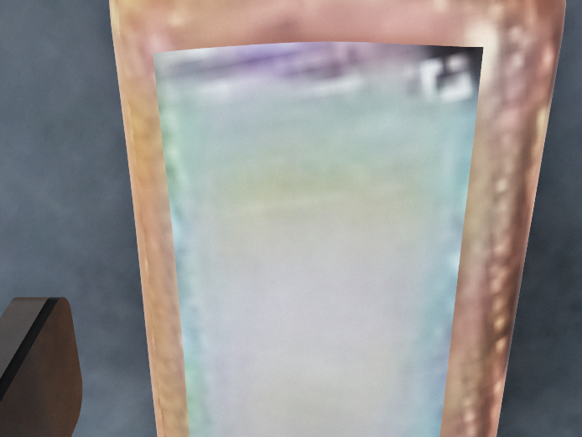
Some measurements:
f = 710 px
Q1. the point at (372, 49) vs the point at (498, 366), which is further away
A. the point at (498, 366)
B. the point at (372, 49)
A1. A

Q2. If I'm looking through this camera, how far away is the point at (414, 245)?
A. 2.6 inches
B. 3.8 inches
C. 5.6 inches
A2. B

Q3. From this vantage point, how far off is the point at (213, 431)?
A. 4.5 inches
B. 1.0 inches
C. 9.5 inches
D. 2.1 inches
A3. A

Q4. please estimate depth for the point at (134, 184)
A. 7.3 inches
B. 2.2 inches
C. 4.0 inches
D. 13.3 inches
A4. C

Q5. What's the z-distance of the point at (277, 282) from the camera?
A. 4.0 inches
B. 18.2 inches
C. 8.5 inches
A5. A

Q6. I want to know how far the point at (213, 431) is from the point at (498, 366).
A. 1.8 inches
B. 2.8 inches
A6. A

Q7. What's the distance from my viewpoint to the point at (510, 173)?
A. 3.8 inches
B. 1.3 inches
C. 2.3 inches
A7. A

